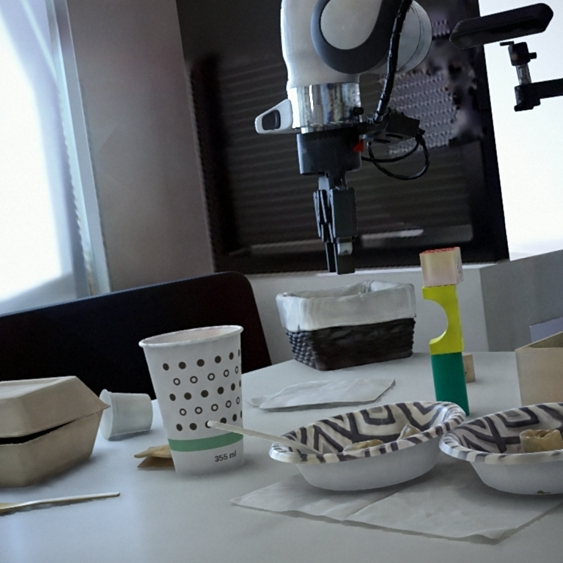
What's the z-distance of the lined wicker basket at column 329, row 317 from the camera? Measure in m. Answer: 1.40 m or so.
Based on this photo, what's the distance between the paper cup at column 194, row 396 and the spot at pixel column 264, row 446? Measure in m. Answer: Approximately 0.12 m.
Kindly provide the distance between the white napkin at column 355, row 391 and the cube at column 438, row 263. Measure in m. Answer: Around 0.24 m, point to point.
